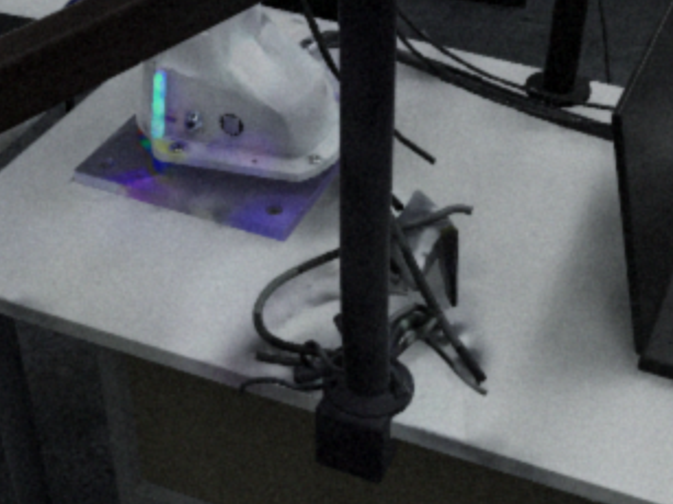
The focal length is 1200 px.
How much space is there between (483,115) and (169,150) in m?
0.355

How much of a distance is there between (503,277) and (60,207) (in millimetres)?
429

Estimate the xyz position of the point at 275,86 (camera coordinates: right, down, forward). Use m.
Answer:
(-0.057, -0.155, 1.149)

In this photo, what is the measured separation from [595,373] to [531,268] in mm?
146

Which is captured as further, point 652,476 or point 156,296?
point 156,296

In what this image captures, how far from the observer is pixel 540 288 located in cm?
108.8

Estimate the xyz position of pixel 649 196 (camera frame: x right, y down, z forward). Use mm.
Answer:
(256, -46, 977)

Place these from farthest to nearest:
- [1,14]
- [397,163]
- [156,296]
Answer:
[1,14]
[397,163]
[156,296]

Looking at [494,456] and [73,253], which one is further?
[73,253]

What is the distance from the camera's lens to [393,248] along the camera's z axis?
3.567ft

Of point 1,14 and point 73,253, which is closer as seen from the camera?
point 73,253

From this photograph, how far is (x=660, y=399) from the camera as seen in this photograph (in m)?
0.976

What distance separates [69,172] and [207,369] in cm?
31.9

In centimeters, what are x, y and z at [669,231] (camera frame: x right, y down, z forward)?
(29.5, -1.9, 105.6)

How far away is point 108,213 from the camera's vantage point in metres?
1.166

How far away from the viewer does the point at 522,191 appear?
1.210 m

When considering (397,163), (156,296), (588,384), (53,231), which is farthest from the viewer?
(397,163)

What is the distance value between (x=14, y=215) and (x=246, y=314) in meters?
0.266

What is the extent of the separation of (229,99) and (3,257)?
0.254 m

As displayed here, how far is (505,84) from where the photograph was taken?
1.331 metres

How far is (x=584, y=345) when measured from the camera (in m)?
1.028

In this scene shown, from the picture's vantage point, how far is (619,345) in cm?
102.9

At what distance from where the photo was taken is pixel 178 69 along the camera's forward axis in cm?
114.9
